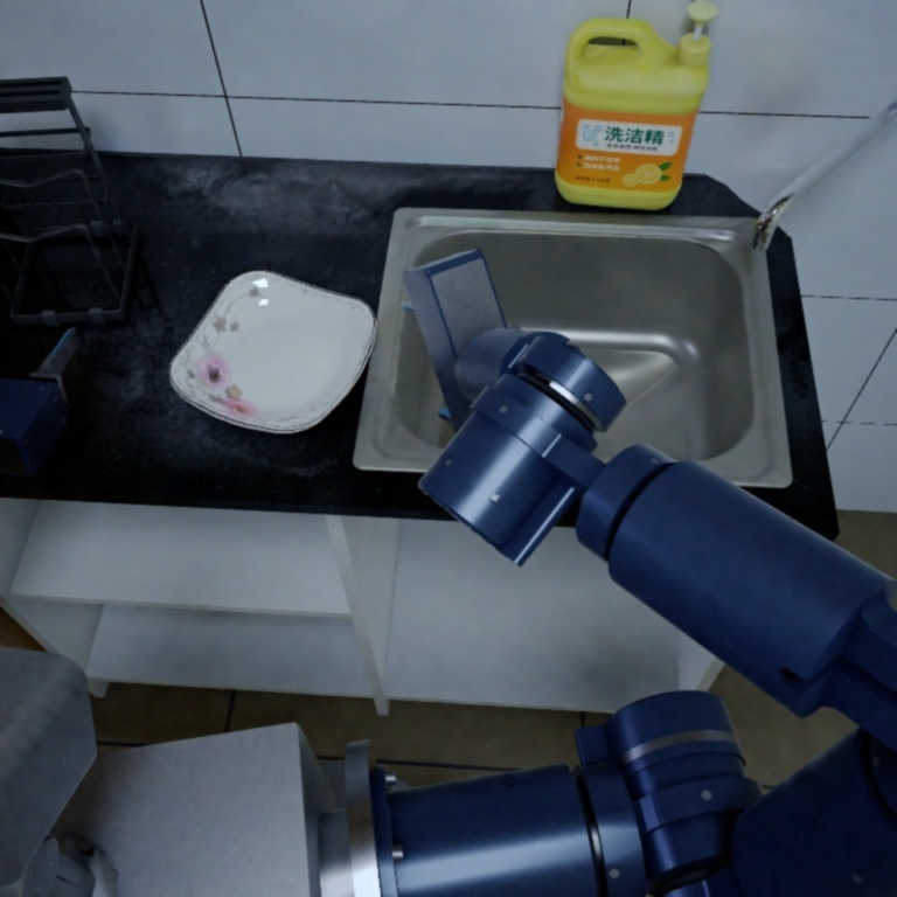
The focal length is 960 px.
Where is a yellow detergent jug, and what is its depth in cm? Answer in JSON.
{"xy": [612, 104], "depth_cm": 101.2}
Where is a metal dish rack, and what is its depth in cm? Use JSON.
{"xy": [15, 101], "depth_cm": 94.1}
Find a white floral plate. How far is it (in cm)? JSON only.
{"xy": [276, 363], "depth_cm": 101.6}
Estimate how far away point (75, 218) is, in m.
1.163
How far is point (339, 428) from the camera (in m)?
0.994
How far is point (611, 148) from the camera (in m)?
1.061
